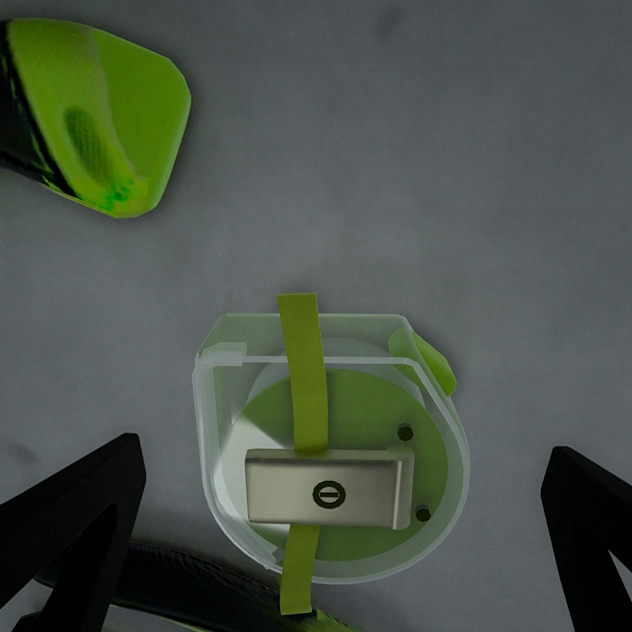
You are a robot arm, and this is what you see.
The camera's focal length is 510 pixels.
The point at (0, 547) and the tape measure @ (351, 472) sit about 2.5 in from each other.
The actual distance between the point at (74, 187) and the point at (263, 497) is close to 2.9 in.
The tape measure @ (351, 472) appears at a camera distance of 4.2 in.
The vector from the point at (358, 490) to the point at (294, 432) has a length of 0.7 in.
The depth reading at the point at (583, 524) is 3.6 in.
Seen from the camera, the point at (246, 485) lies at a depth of 4.3 in.
